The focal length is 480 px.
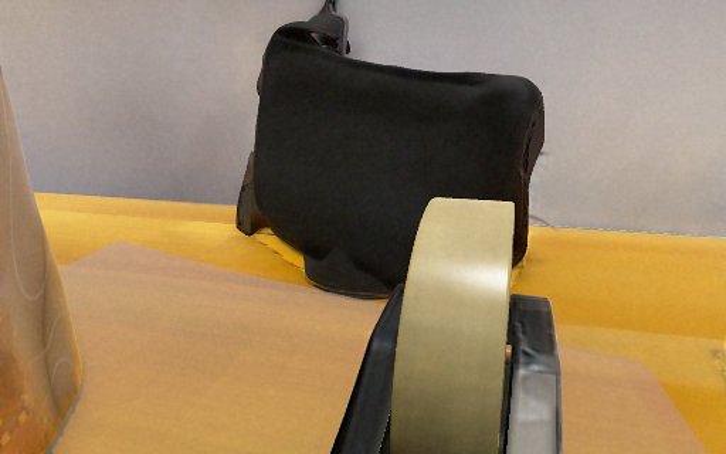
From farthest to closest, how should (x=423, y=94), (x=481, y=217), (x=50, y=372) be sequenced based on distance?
(x=423, y=94) > (x=50, y=372) > (x=481, y=217)

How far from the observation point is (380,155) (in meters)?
0.323

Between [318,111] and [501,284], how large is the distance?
0.887ft

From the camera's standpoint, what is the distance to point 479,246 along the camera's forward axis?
0.380 feet

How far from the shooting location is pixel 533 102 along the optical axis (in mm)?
294

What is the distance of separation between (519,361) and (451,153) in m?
0.189

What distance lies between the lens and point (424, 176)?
31.2 centimetres

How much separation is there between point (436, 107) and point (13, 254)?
23.8 centimetres

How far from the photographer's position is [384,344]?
0.477 feet

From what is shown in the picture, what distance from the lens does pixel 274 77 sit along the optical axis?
0.380 metres

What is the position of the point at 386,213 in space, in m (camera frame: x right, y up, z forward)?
(0.016, 0.009, 0.320)

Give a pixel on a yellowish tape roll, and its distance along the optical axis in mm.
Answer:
(475, 233), 119 mm

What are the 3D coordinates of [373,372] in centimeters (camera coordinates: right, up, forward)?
(0.3, -4.2, 13.9)

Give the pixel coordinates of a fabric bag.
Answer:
(348, 200)

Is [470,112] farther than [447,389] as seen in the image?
Yes

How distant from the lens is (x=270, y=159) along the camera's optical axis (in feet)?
1.251

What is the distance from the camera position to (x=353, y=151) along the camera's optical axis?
1.090 feet

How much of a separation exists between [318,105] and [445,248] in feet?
0.851

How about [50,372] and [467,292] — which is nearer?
[467,292]
